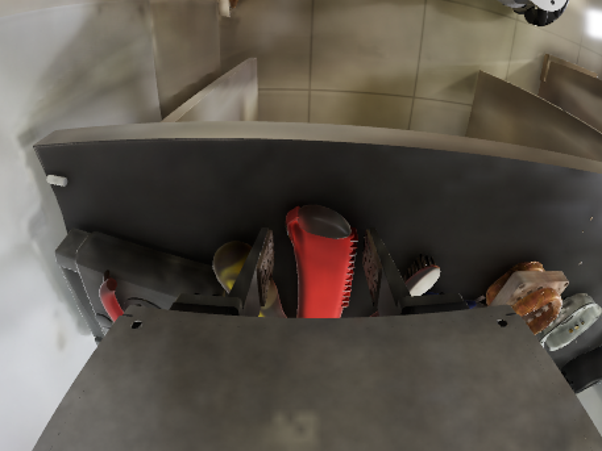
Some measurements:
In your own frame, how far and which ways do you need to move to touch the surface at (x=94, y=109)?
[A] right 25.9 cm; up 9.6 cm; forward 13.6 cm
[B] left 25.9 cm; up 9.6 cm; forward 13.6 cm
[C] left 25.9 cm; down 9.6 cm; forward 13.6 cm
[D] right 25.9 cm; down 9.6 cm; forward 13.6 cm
B
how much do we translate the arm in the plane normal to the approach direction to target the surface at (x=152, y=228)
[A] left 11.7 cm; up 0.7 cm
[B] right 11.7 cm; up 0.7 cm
A
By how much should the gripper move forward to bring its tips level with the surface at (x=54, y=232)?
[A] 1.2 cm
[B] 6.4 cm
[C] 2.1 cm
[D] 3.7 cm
D
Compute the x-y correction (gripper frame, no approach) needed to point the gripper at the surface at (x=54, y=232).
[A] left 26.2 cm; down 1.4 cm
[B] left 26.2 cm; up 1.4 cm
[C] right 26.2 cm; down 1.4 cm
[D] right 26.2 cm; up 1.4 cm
A
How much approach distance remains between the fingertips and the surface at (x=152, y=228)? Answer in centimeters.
0.9 cm.
